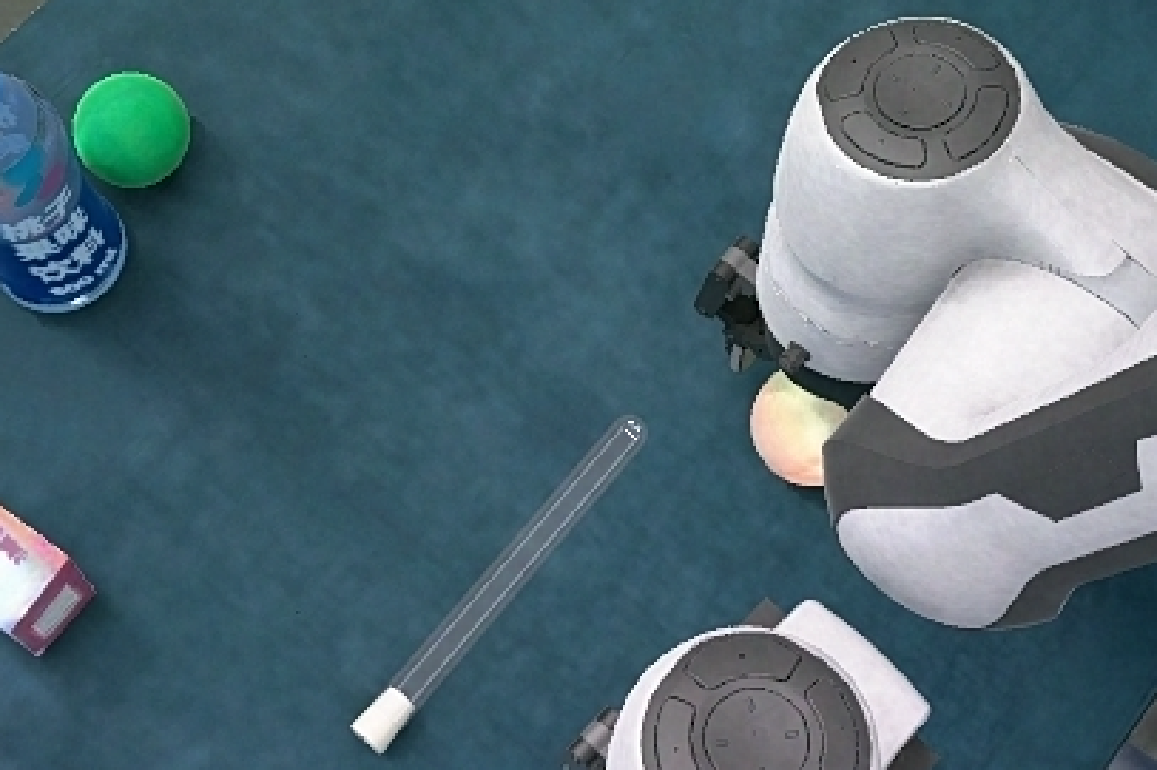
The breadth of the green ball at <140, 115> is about 60 mm.
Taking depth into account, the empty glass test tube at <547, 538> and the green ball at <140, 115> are 311 mm apart.
